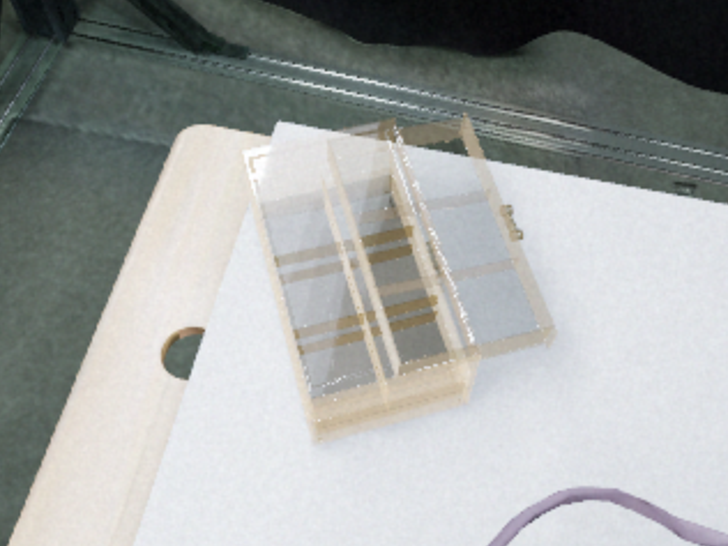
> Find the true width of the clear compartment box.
about 207 mm
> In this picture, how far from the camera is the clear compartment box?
about 682 mm
